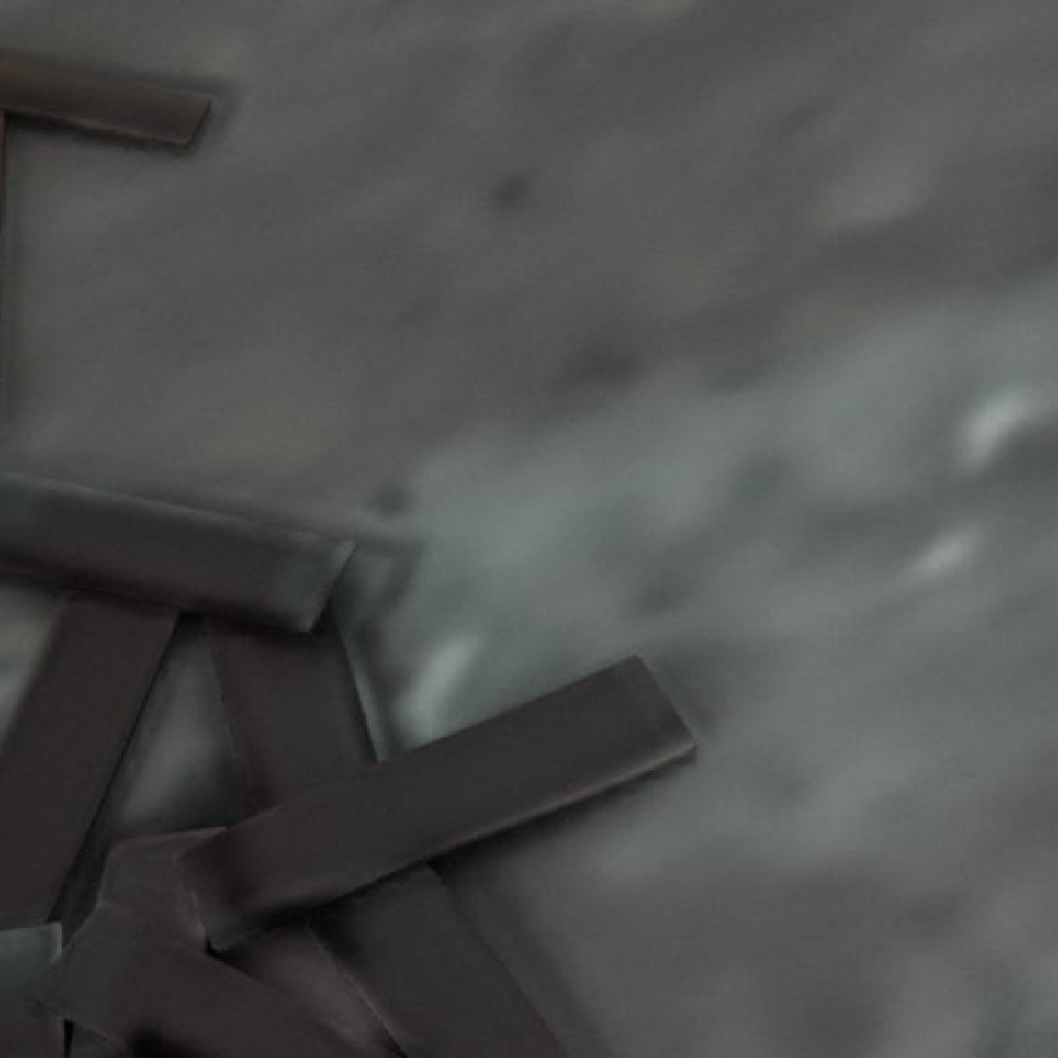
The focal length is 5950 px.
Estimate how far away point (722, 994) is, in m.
0.79
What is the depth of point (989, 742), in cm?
80.7
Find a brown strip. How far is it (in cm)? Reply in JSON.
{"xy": [184, 120], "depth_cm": 90.6}
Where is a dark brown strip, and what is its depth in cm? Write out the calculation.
Location: (520, 777)
Edge pixels: (192, 903), (668, 701)
Size in the image = √((668 − 192)² + (903 − 701)²) = 517 px
Real size ≈ 7.1 cm
Depth = focal length × real size ÷ size in the image = 5950 × 7.1 ÷ 517 = 81.7 cm
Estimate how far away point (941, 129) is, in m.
0.88
